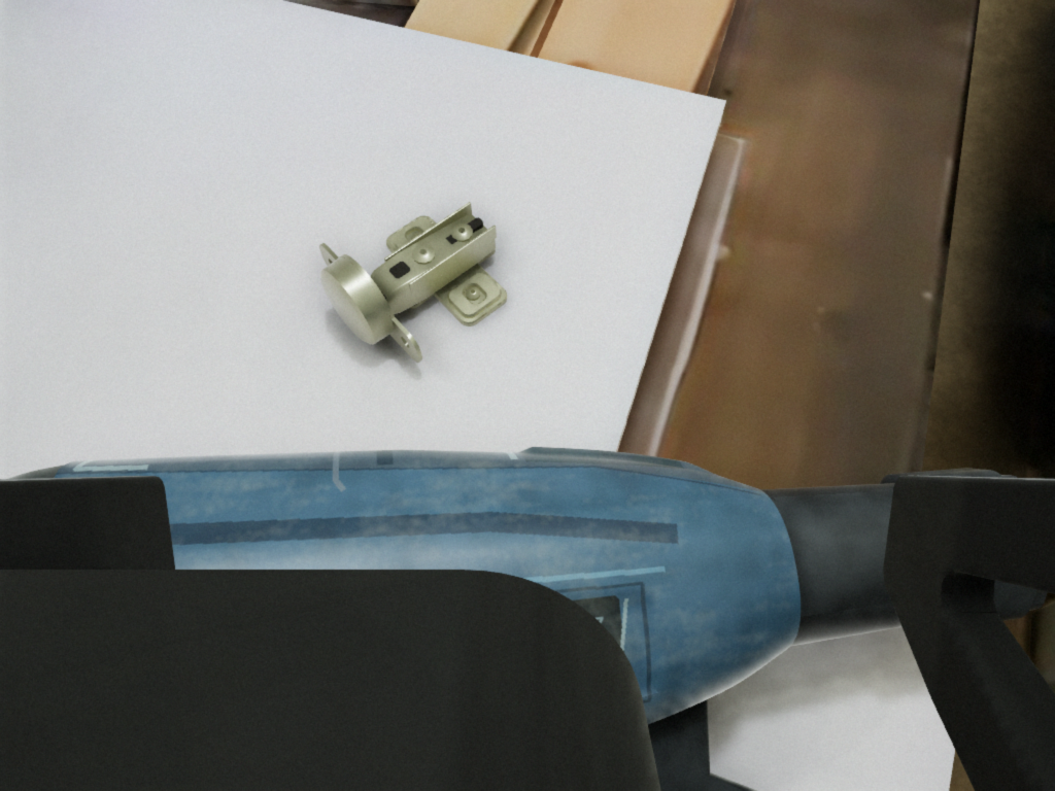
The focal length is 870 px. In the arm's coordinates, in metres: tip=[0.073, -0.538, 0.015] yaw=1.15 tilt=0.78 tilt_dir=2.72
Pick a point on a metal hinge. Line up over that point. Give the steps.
Metal hinge: at (454, 259)
Going straight down, the gripper lands at: (529, 674)
Offset right in the picture ≈ -0.027 m
Offset up in the picture ≈ 0.159 m
Picture right, in the arm's axes = (cos(yaw), sin(yaw)) = (cos(1.15), sin(1.15)) = (0.408, 0.913)
Picture up, in the arm's axes = (-sin(yaw), cos(yaw)) = (-0.913, 0.408)
Move = offset right * picture right + offset up * picture up = -0.027 * (0.408, 0.913) + 0.159 * (-0.913, 0.408) = (-0.156, 0.040) m
Target = tip + move = (0.073, -0.538) + (-0.156, 0.040) = (-0.083, -0.498) m
Distance to move = sqrt((-0.156)^2 + 0.040^2) = 0.161 m
Lined up already (within 0.02 m)? 0.161 >= 0.02, so no
